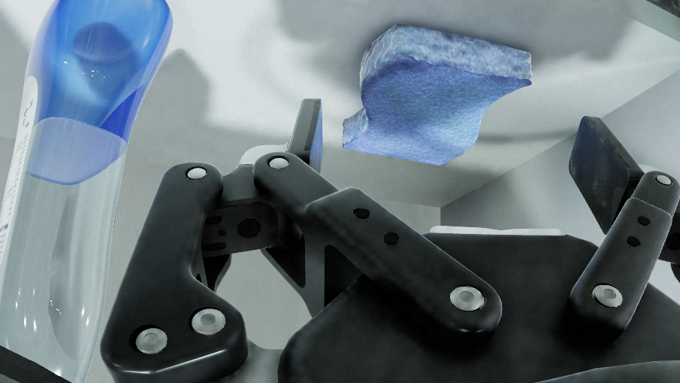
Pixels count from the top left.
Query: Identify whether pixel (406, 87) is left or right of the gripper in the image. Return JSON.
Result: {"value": "left"}
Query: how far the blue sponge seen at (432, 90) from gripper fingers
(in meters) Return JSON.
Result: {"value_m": 0.060}
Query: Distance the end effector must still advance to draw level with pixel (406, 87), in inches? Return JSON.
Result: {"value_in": 2.3}
